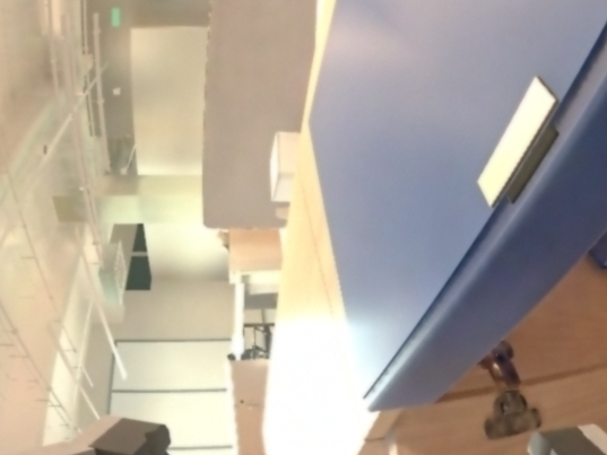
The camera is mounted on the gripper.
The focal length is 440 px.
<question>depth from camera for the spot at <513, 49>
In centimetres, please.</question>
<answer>roughly 9.6cm</answer>
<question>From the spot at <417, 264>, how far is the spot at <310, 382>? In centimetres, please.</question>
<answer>roughly 42.2cm</answer>
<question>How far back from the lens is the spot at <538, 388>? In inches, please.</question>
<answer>roughly 13.7in</answer>
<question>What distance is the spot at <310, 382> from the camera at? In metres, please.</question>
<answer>roughly 0.532m</answer>
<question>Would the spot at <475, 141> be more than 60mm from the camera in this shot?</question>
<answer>yes</answer>
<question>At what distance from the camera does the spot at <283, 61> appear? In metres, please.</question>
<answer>roughly 1.209m</answer>
